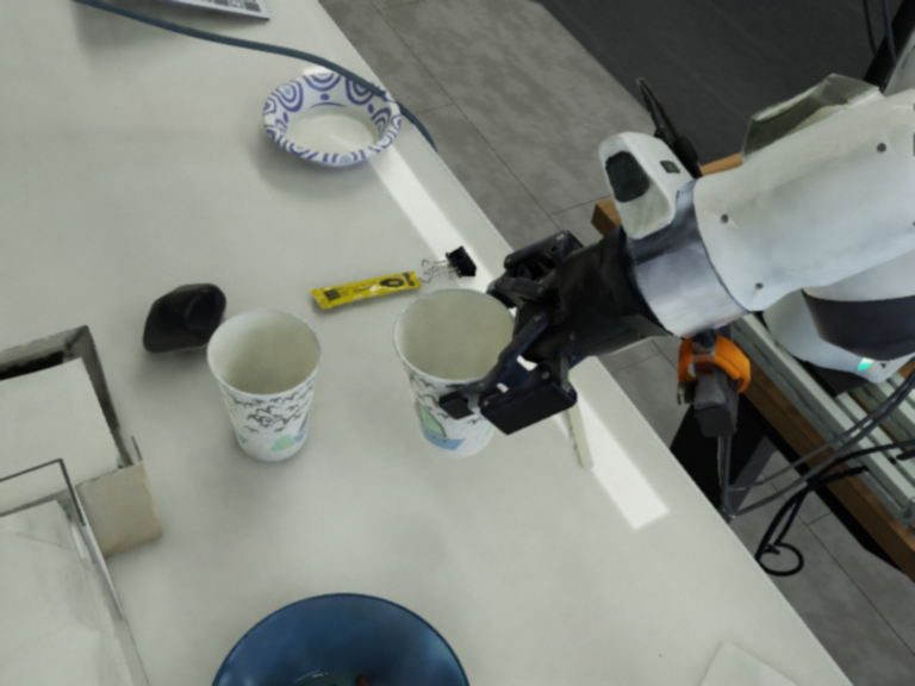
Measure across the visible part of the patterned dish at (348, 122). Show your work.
Real size: about 14.9 cm
Edge pixels: (263, 119), (401, 119)
Apparent size = 401 - 263 = 138 px
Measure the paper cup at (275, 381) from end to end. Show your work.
Real size: about 12.5 cm
Edge pixels: (247, 311), (301, 445)
Apparent size = sqrt((301 - 247)^2 + (445 - 311)^2) = 144 px
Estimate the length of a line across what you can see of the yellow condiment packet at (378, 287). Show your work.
Real size: about 10.6 cm
Edge pixels: (315, 299), (418, 280)
Apparent size = sqrt((418 - 315)^2 + (299 - 280)^2) = 105 px
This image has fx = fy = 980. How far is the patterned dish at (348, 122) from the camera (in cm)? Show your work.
Depth = focal length * real size / apparent size = 980 * 14.9 / 138 = 105.8 cm
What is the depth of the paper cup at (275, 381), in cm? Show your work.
Depth = focal length * real size / apparent size = 980 * 12.5 / 144 = 85.1 cm
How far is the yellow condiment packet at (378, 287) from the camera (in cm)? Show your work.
Depth = focal length * real size / apparent size = 980 * 10.6 / 105 = 98.9 cm
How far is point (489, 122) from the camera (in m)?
2.520
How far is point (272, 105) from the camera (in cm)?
106.8
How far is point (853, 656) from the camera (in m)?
1.692
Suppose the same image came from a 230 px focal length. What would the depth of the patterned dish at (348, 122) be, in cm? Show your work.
Depth = focal length * real size / apparent size = 230 * 14.9 / 138 = 24.8 cm
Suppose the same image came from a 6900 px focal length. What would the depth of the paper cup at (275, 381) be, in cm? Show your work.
Depth = focal length * real size / apparent size = 6900 * 12.5 / 144 = 599.0 cm
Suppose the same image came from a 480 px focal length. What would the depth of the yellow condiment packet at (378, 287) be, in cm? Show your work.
Depth = focal length * real size / apparent size = 480 * 10.6 / 105 = 48.5 cm
